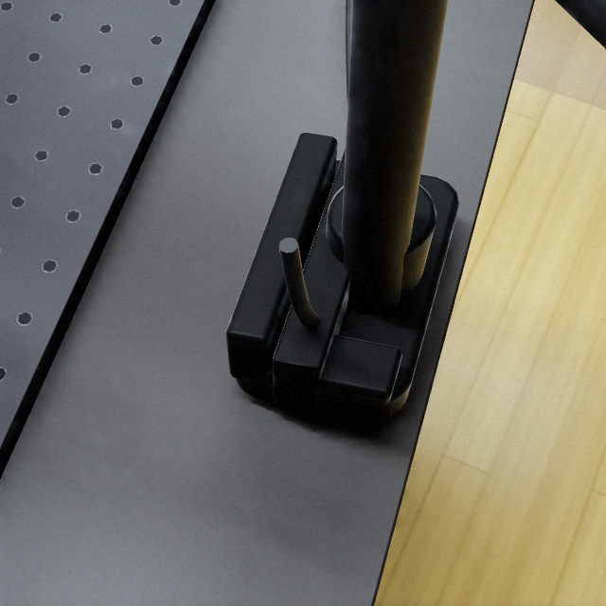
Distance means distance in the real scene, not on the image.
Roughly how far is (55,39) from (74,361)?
0.162m

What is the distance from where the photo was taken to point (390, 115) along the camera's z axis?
0.298 m

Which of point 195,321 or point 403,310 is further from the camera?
point 195,321

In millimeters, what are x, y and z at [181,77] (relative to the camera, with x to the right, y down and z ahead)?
(-58, -107, 496)

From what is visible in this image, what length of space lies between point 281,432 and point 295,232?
0.080 metres

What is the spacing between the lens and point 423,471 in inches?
47.85

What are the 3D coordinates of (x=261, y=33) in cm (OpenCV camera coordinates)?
(-2.0, -13.1, 50.8)

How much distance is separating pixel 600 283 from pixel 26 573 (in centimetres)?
107.1

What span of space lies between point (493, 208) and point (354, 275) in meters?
1.041

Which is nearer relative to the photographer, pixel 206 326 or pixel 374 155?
pixel 374 155

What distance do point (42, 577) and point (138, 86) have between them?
0.220 meters

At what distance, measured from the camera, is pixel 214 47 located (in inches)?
19.85

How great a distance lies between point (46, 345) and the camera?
415mm

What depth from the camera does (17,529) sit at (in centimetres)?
39.3

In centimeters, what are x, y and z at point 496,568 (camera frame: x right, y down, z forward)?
(21.4, 29.4, 116.1)

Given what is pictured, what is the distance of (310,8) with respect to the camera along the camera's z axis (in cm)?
51.6

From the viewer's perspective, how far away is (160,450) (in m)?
0.408

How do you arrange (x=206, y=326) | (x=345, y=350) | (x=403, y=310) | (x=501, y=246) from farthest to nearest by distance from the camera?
(x=501, y=246)
(x=206, y=326)
(x=403, y=310)
(x=345, y=350)

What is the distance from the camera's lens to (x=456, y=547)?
46.14 inches

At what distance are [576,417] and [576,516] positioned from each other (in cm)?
12.2

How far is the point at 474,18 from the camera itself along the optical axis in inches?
20.17

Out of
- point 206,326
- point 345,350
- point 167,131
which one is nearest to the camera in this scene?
point 345,350

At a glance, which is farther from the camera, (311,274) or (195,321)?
(195,321)
